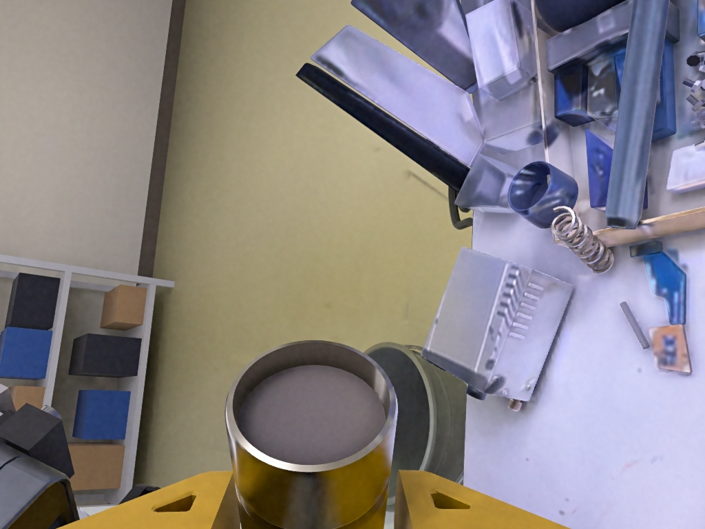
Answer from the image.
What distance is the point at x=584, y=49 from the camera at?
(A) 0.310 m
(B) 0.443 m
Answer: (A)
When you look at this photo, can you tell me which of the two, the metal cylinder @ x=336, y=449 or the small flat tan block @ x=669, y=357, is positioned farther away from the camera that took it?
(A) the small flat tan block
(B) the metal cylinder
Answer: (A)
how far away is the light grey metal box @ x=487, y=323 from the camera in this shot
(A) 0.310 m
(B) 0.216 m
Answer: (A)
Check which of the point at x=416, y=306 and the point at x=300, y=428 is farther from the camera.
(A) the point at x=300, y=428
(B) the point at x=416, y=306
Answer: (B)
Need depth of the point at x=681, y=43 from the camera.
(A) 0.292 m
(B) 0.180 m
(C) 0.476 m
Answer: (A)
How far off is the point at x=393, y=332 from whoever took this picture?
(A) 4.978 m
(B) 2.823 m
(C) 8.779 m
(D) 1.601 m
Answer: (D)
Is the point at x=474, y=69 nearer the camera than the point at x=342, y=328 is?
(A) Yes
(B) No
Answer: (A)
